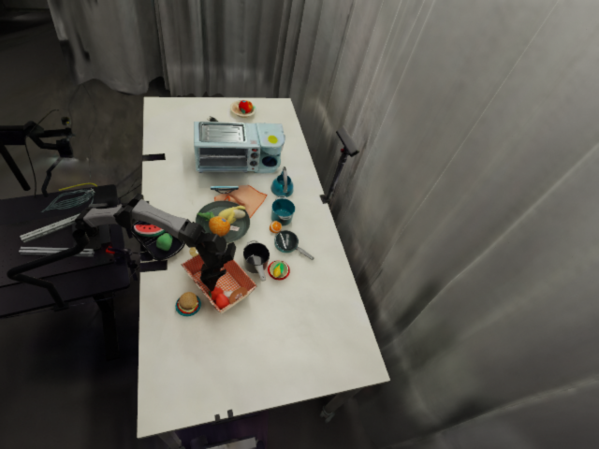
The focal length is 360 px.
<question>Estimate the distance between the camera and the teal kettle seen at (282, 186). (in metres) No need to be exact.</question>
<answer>1.8</answer>
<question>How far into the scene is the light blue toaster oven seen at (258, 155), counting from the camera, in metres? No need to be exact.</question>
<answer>1.8</answer>
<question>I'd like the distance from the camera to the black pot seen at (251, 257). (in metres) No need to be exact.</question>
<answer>1.6</answer>
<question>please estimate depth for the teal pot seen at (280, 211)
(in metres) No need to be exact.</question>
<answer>1.8</answer>
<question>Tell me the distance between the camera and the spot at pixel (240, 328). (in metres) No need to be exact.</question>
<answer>1.4</answer>
